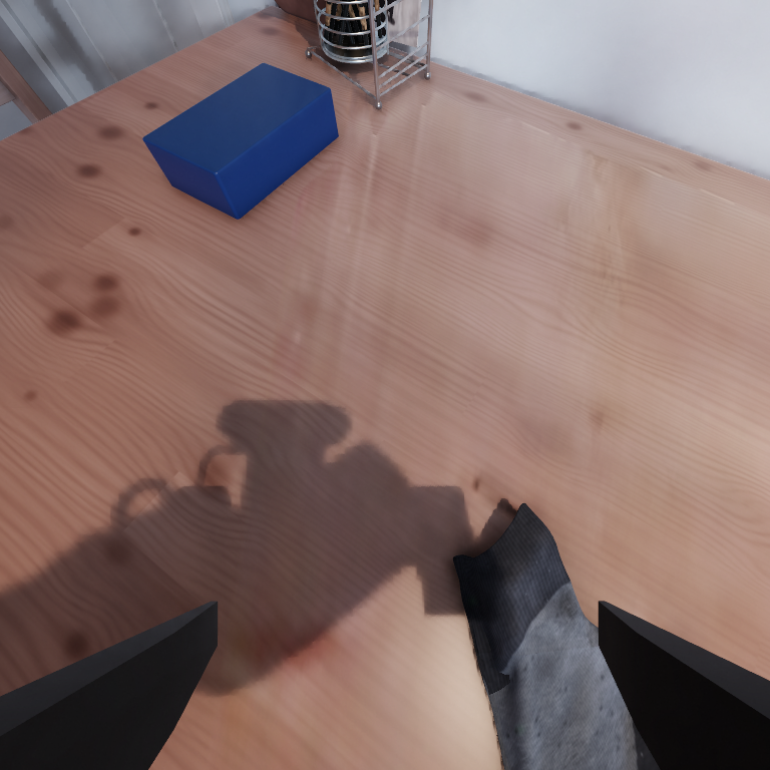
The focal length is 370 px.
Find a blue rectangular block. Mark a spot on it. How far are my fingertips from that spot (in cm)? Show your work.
Where the fingertips would meet: at (407, 629), depth ≈ 8.5 cm
Blue rectangular block: at (257, 148), depth ≈ 31.2 cm
Forward = object depth − fingertip depth = 31.2 − 8.5 = 22.7 cm
Right of the fingertips ≈ -13.5 cm
Down from the fingertips ≈ -25.7 cm
Distance = √(forward² + right² + down²) = √(22.7² + (-13.5)² + (-25.7)²) = 36.9 cm
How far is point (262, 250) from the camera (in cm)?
31.7
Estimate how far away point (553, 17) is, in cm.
38.5
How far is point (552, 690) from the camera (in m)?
0.17
